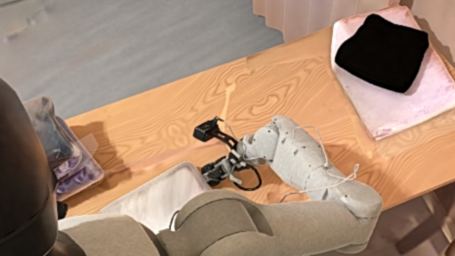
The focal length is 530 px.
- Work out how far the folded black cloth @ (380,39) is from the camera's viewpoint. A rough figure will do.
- The depth is 1.5 m.
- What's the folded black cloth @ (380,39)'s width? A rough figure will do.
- I'd put it at 0.2 m.
